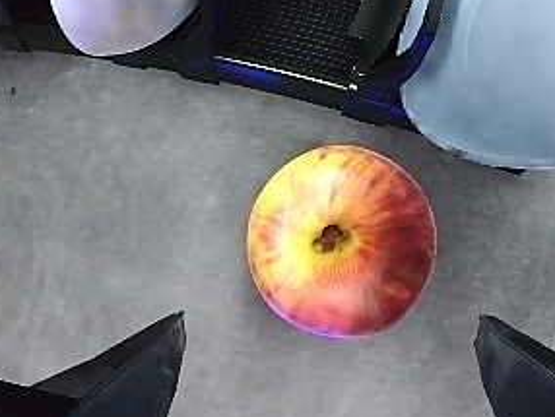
Q: distance between the spot at pixel 117,340 and the spot at pixel 301,191? Give it in m. -> Roughly 0.122 metres.
Which has the larger distance to the camera, the spot at pixel 198,41 or the spot at pixel 522,348? -> The more distant is the spot at pixel 198,41.
Judge whether the spot at pixel 550,353 lies more than 0.2 metres away from the camera. True or false? -> false
farther from camera: the spot at pixel 158,241 or the spot at pixel 301,191? -> It's the spot at pixel 158,241.
What's the distance to the spot at pixel 193,241 from the camera position? Give it in m. -> It's 0.210 metres away.
Is the gap between the camera and the spot at pixel 117,340 smaller than 0.1 metres? True or false? -> false
